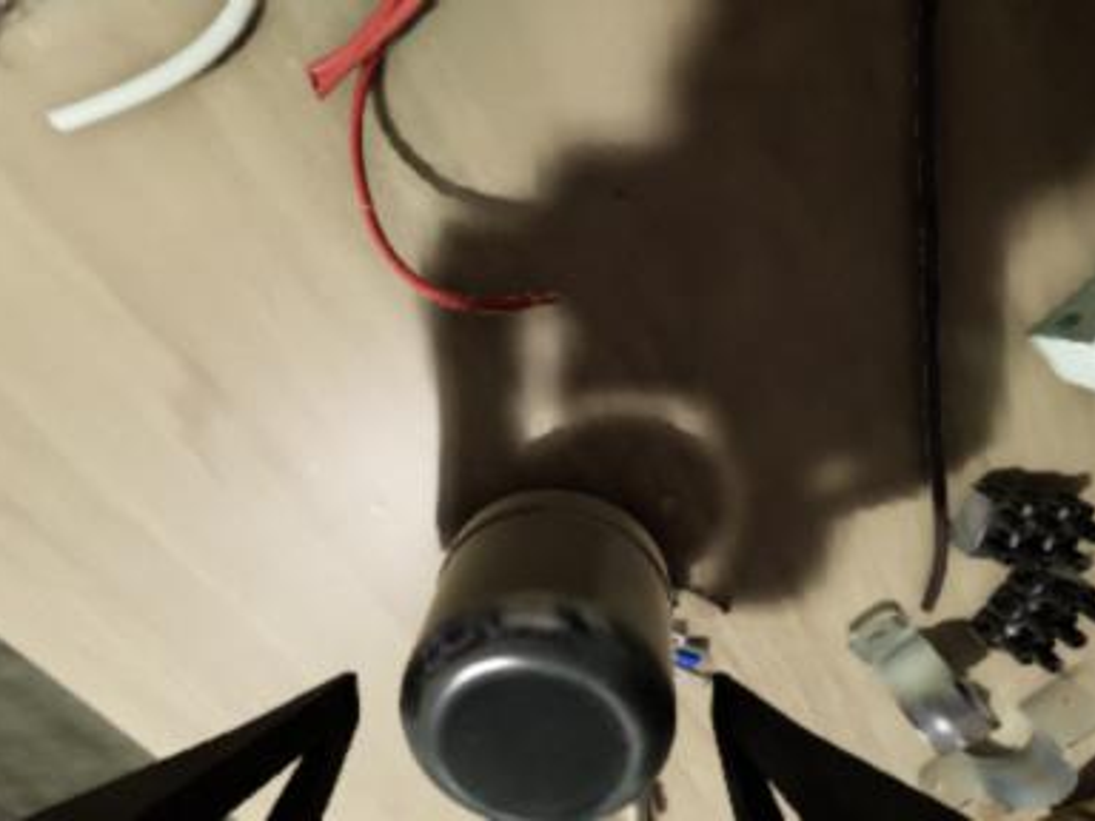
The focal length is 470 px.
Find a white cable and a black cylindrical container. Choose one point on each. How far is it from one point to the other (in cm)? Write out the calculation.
White cable: pixel (229, 32), depth ~ 9.8 cm
Black cylindrical container: pixel (511, 628), depth ~ 9.7 cm
Gap in the image plane ~ 13.8 cm
Depth gap = 9.8 - 9.7 = 0.1 cm
Straight-line distance = sqrt(gap in the image plane**2 + depth gap**2) = sqrt(13.8**2 + 0.1**2) = 13.8 cm
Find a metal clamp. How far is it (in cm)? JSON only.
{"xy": [1036, 762], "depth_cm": 17.7}
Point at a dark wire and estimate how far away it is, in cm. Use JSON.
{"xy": [928, 200], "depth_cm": 11.1}
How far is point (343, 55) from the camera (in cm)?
9.4
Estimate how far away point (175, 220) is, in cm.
11.7
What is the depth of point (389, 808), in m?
0.195
